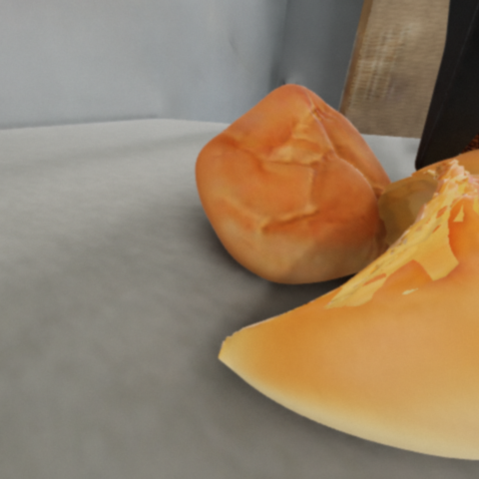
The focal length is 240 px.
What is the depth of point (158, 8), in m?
0.53
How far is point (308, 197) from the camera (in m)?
0.07
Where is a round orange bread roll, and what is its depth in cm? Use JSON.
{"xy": [296, 204], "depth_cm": 7.1}
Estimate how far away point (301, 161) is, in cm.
7.9
